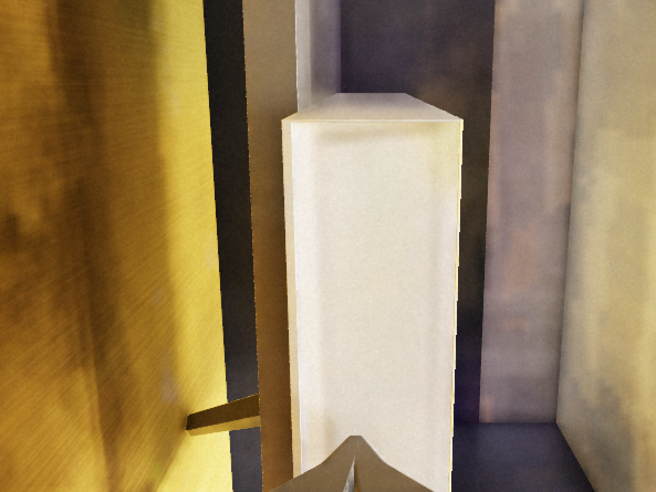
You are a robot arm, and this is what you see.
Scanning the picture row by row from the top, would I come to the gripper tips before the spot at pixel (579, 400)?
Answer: no
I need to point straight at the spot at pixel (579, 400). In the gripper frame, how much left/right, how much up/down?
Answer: right: 16.9 cm; down: 14.4 cm
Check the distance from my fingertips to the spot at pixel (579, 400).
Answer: 37.0 cm
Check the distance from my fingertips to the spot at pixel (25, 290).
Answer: 19.4 cm
